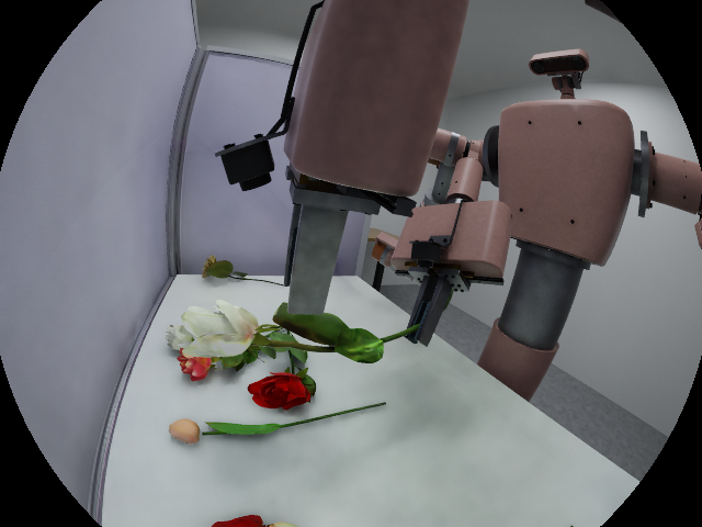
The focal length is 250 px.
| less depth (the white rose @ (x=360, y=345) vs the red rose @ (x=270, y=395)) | The white rose |
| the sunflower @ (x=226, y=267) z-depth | 65.0 cm |
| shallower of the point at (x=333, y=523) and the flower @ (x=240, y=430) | The point at (x=333, y=523) |
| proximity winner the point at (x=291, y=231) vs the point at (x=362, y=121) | The point at (x=362, y=121) |
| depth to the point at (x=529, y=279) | 40.5 cm |
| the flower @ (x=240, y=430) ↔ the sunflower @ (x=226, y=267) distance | 51.3 cm |
